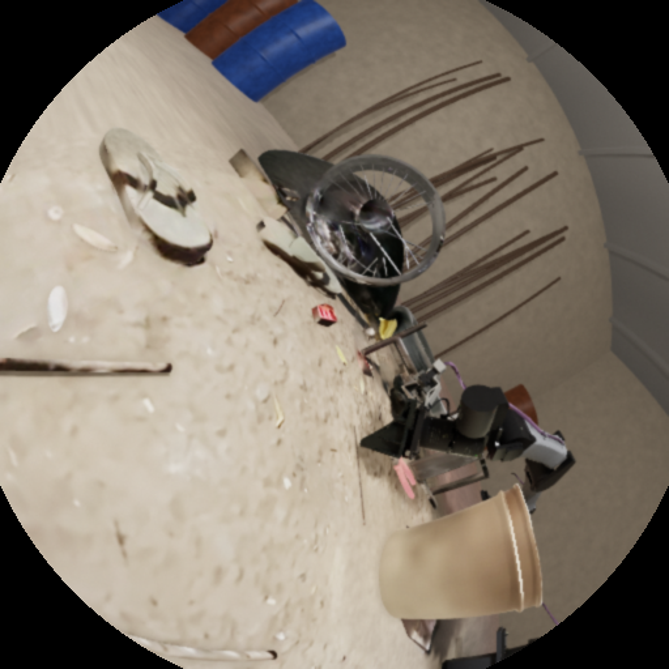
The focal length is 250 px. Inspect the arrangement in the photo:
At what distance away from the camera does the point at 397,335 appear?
2.179 feet

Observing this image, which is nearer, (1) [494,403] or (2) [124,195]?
(2) [124,195]

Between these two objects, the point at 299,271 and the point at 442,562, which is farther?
the point at 299,271

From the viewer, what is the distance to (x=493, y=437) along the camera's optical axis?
32.3 centimetres

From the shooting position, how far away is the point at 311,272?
1.859 feet

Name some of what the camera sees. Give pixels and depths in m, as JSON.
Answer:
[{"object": "dark twig", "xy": [145, 366], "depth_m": 0.173}, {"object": "beige plastic bucket", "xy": [429, 579], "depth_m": 0.232}, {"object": "sandal", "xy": [268, 230], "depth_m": 0.474}]

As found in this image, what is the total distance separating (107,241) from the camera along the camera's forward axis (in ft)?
0.579

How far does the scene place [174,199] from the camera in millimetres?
263

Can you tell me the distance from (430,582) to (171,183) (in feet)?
2.302

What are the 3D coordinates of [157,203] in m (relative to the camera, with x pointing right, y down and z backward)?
(-0.222, -0.165, -0.233)

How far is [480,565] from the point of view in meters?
0.204

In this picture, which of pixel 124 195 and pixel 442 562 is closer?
pixel 124 195

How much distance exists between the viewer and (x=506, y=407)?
28.9cm

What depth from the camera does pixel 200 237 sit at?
28.7 cm

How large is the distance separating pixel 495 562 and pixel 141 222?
0.621 metres

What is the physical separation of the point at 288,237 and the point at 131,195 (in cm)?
37.2

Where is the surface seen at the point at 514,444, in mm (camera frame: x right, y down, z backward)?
(281, 172, -299)

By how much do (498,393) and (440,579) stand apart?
298mm
